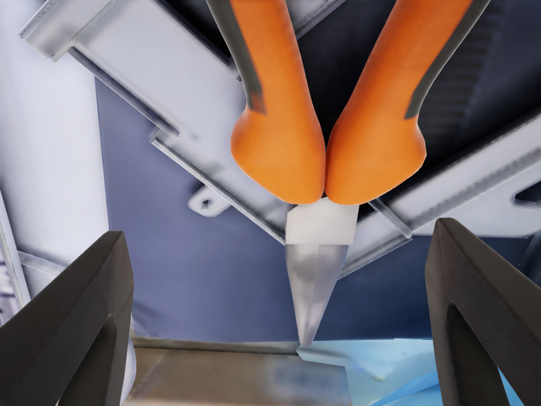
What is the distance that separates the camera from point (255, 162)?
13.3cm

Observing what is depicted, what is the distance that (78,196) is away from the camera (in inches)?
7.05

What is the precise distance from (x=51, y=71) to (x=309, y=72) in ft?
0.207

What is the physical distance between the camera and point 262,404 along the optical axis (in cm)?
22.1

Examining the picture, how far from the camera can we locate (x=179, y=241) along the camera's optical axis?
18.7 cm

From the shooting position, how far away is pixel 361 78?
0.434 feet

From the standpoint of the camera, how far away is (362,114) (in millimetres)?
129

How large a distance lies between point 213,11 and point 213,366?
149 mm

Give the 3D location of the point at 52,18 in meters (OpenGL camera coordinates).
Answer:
(-0.047, 0.039, -0.132)

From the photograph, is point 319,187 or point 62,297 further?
point 319,187

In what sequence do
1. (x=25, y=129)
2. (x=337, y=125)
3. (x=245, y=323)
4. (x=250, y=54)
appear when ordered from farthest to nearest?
(x=245, y=323)
(x=25, y=129)
(x=337, y=125)
(x=250, y=54)

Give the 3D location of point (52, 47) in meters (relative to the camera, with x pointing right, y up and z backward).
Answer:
(-0.048, 0.034, -0.137)

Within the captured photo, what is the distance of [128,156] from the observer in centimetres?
16.5

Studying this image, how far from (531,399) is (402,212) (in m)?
0.103

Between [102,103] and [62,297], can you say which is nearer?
[62,297]

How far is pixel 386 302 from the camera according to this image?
213mm

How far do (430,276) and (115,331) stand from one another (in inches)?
2.20

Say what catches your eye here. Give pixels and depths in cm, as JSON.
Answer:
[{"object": "orange needle nose pliers", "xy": [425, 39], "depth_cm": 11.5}]
